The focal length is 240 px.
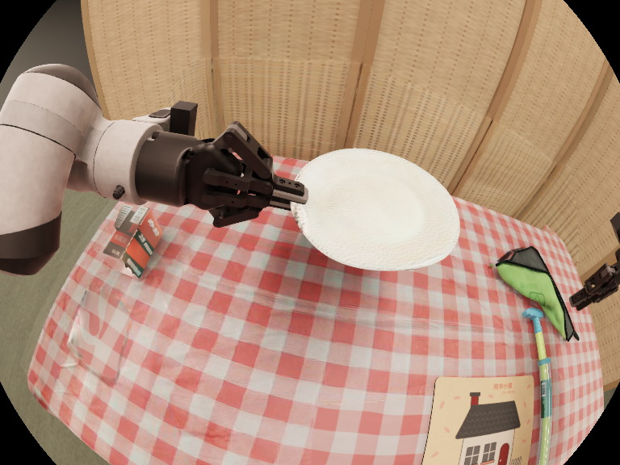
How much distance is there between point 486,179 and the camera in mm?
775

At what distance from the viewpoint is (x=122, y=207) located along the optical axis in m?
0.327

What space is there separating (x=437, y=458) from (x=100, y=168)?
0.533 meters

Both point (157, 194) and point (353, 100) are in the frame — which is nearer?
point (157, 194)

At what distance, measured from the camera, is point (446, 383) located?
265mm

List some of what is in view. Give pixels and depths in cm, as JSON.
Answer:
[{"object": "white round plate", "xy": [367, 193], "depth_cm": 28.1}, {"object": "box", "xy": [149, 234], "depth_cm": 33.9}]

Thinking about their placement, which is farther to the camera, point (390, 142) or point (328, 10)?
point (390, 142)

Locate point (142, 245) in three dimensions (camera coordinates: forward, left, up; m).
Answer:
(0.321, 0.275, -0.022)

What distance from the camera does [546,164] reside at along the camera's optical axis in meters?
0.640

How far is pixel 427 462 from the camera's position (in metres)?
0.186

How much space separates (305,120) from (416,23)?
1.555 ft

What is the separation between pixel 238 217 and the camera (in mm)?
253

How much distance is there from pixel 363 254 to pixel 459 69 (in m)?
0.706

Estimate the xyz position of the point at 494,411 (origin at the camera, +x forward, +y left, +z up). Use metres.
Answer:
(0.224, -0.303, -0.294)

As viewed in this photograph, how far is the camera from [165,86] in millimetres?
674

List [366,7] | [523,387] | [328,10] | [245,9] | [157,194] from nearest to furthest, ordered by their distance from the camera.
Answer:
[157,194] → [523,387] → [366,7] → [328,10] → [245,9]

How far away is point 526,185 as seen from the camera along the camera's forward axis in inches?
29.63

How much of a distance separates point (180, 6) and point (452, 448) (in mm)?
1295
